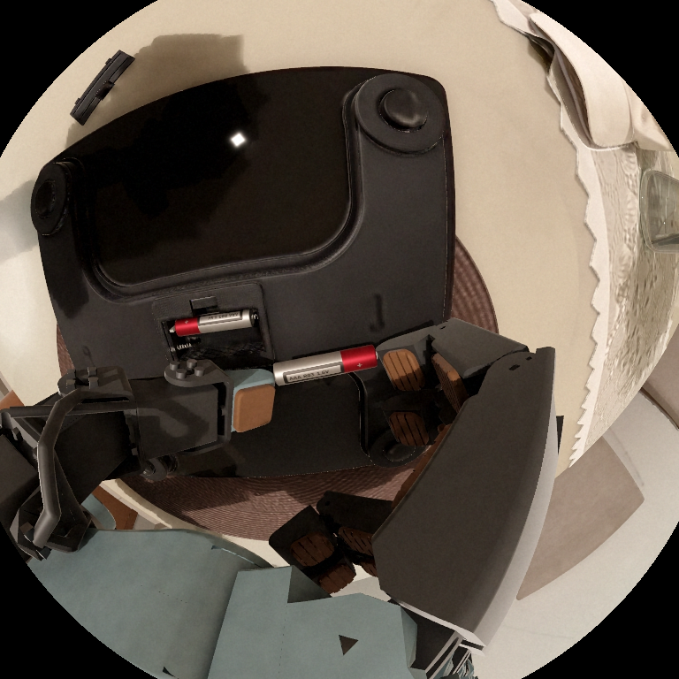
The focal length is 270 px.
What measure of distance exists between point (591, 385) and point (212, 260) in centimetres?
41.8

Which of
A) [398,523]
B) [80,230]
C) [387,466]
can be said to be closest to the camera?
[398,523]

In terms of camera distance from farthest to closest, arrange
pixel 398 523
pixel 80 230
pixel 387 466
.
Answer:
pixel 387 466
pixel 80 230
pixel 398 523

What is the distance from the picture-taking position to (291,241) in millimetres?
124

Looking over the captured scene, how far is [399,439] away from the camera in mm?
110

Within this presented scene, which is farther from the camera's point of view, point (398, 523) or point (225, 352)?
point (225, 352)

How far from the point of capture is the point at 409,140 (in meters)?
0.095

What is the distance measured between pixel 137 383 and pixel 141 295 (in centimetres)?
7.3

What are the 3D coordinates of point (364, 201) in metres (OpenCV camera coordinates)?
(0.012, -0.064, 0.110)

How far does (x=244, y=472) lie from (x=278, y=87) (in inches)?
10.23

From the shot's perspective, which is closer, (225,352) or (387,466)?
(225,352)

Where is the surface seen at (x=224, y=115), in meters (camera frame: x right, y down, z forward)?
(-0.057, -0.112, 0.090)

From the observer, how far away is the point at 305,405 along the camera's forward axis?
0.166 meters

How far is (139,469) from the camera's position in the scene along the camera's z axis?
0.064m

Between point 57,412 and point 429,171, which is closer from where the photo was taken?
point 57,412

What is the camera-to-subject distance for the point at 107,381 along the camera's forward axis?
0.056 m

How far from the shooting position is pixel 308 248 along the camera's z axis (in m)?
0.127

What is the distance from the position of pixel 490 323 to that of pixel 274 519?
0.279 metres

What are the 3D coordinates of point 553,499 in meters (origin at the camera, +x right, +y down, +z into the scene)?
(0.541, 0.404, 0.430)

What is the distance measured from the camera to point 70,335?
111 mm

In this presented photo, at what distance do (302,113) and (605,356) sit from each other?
0.390 metres

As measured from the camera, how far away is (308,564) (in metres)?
0.084

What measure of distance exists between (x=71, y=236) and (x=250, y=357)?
0.136 meters
